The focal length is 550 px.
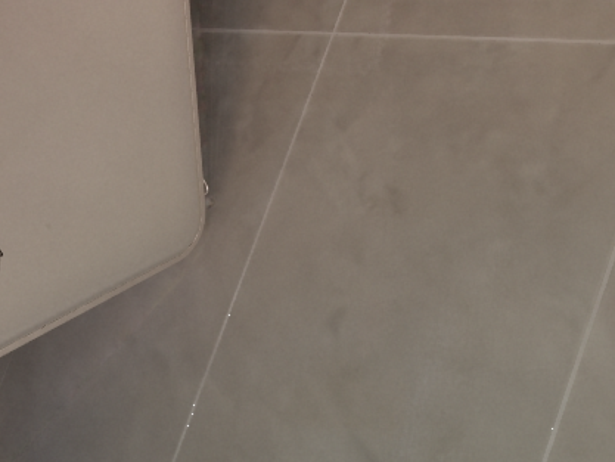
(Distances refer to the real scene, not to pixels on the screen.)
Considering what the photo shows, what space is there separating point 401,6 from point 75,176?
0.491 metres

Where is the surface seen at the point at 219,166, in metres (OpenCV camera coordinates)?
(-0.139, -0.099, 0.842)

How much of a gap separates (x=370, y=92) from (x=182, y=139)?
0.261 meters

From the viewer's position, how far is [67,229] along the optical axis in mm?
586

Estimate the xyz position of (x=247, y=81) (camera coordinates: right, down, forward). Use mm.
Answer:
(-98, -231, 865)

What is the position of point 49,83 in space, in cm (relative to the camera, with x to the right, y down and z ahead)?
(-25.8, -14.7, 53.2)

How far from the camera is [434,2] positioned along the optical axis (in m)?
0.760

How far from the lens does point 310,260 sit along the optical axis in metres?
0.728

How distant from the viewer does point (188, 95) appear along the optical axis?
2.282 feet

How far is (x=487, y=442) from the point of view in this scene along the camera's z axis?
58.0cm

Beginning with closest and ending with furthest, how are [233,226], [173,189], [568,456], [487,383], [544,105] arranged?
[568,456]
[487,383]
[544,105]
[173,189]
[233,226]

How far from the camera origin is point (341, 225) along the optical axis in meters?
0.723

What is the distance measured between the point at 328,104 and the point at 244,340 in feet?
1.142

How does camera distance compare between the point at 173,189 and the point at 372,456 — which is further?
the point at 173,189

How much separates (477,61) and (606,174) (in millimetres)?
207

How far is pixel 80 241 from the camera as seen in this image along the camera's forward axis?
1.983 feet

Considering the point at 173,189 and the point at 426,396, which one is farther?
the point at 173,189

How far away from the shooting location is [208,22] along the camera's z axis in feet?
3.088

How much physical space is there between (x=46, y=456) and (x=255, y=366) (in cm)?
41.1

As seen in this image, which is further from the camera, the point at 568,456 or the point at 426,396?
the point at 426,396

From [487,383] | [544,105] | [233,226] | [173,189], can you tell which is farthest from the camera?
[233,226]

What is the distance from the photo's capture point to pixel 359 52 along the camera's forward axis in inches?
31.08

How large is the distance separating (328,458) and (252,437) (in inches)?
4.15
